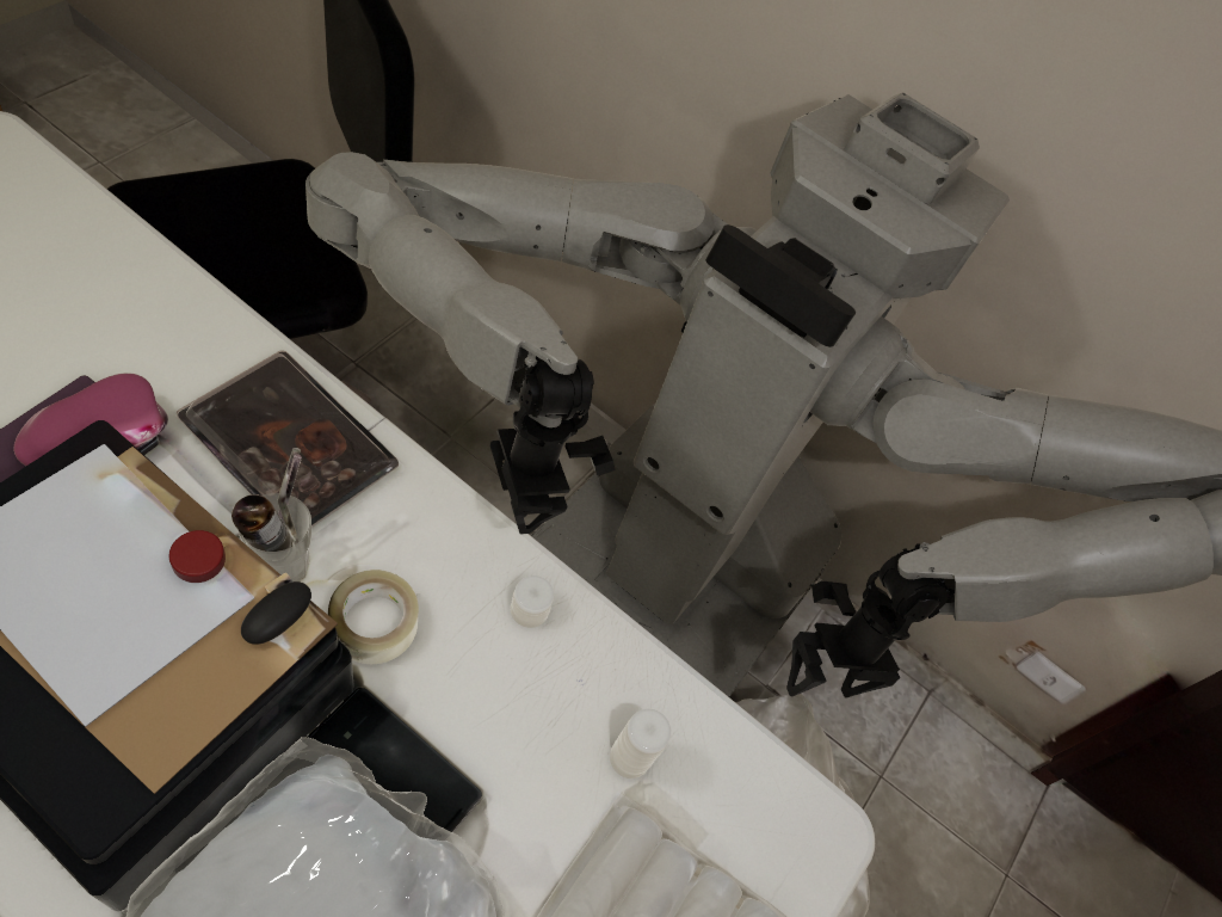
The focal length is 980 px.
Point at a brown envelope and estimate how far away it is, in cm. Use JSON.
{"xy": [223, 669], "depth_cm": 107.7}
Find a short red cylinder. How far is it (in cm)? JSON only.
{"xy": [205, 548], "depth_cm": 112.2}
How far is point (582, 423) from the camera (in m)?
1.14
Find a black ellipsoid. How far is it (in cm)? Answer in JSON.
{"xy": [272, 615], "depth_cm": 109.1}
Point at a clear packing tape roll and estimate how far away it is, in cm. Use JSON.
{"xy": [401, 634], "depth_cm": 125.2}
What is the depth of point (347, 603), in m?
1.28
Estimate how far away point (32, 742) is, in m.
1.00
